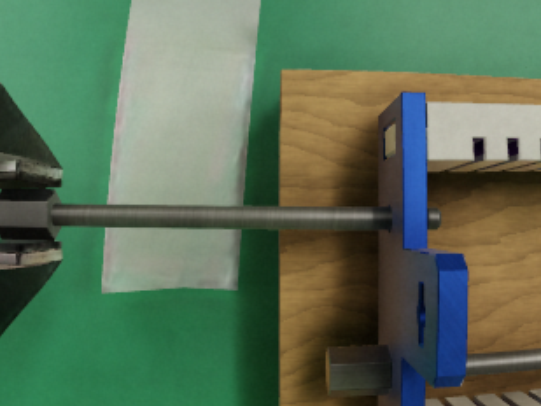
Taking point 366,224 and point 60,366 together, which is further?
point 60,366

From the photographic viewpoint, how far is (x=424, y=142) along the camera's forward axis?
146mm

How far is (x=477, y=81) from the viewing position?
0.595 ft

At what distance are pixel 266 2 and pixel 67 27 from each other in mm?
75

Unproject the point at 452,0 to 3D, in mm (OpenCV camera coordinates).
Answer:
(68, -76, 223)

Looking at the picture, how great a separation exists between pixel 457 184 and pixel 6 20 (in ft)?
0.576

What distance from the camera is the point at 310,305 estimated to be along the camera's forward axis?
7.05 inches

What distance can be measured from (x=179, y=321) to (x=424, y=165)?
11.2 centimetres

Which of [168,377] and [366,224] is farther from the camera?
[168,377]

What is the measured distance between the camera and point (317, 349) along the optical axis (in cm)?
17.9

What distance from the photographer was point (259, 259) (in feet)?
0.722

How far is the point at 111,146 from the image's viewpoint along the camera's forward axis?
22.2cm

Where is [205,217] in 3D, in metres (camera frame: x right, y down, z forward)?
(-0.016, 0.004, 0.159)

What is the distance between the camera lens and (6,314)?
0.133m

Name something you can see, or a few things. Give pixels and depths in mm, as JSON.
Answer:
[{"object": "rod", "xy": [42, 210], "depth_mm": 157}, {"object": "plate", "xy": [417, 305], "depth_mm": 129}]

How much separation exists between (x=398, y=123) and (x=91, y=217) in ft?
0.265

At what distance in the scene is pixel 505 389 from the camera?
178mm
